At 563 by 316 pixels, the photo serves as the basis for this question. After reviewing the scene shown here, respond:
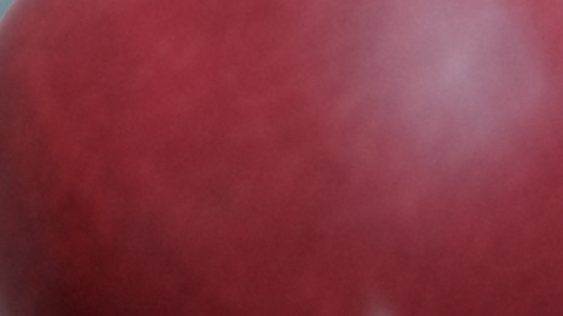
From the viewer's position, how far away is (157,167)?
92 mm

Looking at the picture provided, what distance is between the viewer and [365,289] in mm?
91

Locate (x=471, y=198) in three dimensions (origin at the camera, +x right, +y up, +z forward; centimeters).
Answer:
(1.5, -0.3, 9.3)

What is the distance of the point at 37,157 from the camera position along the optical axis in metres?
0.097

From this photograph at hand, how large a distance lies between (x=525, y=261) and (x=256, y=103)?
0.086 feet

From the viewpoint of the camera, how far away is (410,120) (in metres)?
0.092

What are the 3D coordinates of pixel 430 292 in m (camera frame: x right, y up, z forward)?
(0.012, -0.011, 0.092)

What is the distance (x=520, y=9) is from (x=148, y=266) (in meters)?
0.039

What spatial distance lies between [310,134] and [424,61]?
12 mm

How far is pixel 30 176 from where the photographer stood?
0.097 m

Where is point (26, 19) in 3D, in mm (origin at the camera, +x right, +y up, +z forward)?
(-23, 13, 104)

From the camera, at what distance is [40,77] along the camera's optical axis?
9.9 cm

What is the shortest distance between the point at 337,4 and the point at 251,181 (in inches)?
0.66

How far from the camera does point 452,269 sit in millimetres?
93

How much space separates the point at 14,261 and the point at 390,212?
0.108 ft

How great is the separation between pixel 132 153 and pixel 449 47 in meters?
0.028

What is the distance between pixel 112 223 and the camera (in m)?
0.092

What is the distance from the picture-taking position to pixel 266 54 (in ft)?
0.305
